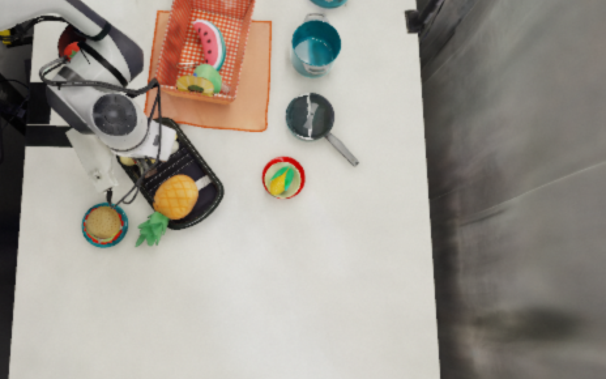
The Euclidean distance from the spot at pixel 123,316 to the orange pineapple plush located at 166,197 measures 0.27 metres.
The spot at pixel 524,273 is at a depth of 1.11 metres.
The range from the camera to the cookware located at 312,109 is 1.35 metres.
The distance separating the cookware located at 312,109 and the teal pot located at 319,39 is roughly 0.20 metres.
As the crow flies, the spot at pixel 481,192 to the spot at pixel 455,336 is 0.40 metres.
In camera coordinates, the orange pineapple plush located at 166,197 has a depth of 1.24 metres.
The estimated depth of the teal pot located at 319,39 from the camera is 1.43 metres.
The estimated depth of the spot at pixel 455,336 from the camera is 1.51 metres.
